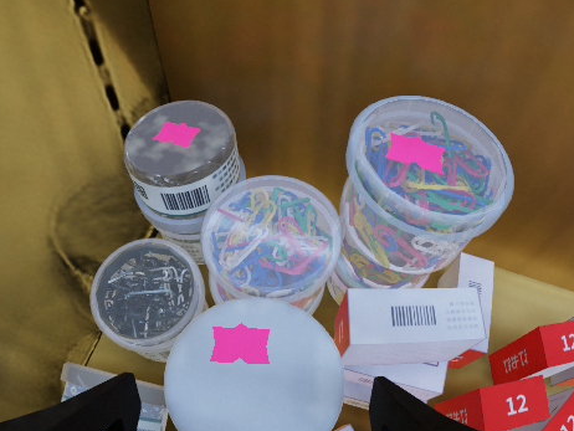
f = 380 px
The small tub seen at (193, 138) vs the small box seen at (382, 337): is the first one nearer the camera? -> no
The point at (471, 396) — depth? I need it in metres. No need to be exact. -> 0.14 metres
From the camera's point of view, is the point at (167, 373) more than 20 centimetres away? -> no
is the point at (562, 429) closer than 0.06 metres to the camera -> no
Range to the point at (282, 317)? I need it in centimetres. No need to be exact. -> 12 centimetres
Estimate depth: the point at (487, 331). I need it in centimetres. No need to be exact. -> 16 centimetres
